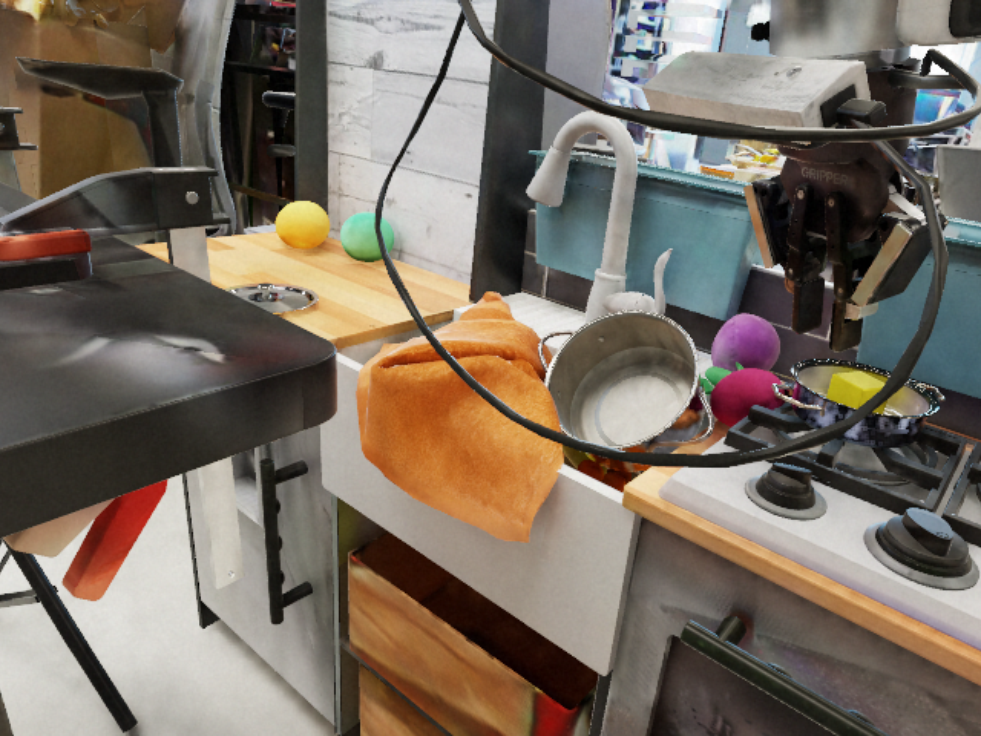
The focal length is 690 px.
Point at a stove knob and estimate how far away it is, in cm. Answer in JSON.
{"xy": [934, 552], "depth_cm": 37.0}
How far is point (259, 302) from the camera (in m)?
0.686
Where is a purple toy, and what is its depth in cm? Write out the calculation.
Pixel: (748, 347)
Edge pixels: (712, 343), (779, 343)
Apparent size = 779 - 712 = 67 px
Real size ≈ 5.9 cm
Distance from the camera = focal length * real size / apparent size = 690 * 5.9 / 67 = 60.8 cm
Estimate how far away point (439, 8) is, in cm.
77.2
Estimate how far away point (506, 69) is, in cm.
70.2
